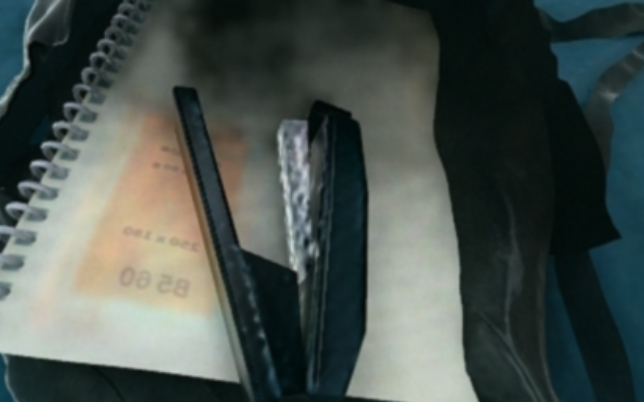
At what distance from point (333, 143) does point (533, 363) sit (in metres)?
0.113

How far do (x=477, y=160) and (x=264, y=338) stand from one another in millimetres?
144

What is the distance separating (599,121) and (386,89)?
0.427ft

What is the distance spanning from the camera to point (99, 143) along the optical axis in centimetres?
12.8

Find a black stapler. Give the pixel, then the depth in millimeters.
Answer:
(288, 310), 101 millimeters

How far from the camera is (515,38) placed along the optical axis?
24.6 centimetres

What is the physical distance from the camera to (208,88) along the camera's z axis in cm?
16.0

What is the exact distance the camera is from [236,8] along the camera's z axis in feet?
0.633

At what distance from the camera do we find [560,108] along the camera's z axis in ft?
0.626

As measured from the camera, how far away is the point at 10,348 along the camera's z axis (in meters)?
0.089

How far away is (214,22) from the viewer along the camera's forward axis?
0.182 meters

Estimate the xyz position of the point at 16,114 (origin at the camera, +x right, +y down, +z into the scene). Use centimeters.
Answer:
(-19.3, -5.5, 19.5)

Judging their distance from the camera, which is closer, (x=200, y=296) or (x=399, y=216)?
(x=200, y=296)

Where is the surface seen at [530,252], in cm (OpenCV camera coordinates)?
(8.8, 2.2, 15.0)

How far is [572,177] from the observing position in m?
0.174

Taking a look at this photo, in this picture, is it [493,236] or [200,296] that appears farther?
[493,236]

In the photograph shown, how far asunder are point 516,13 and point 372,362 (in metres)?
0.249

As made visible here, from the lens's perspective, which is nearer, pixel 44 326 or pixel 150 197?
pixel 44 326
